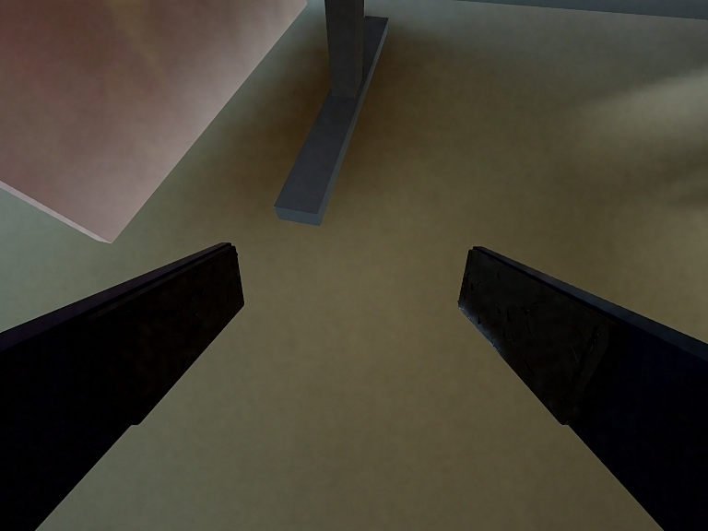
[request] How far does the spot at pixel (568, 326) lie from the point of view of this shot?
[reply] ~0.047 m.
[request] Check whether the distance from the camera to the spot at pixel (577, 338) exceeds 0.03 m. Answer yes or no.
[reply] Yes.
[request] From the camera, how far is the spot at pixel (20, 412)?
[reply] ~0.031 m.
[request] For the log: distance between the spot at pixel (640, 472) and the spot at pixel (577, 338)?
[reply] ~0.021 m.
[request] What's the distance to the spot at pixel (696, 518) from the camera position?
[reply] ~0.031 m.
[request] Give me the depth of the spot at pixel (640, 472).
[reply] ~0.037 m.
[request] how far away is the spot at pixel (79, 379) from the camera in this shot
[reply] ~0.038 m.
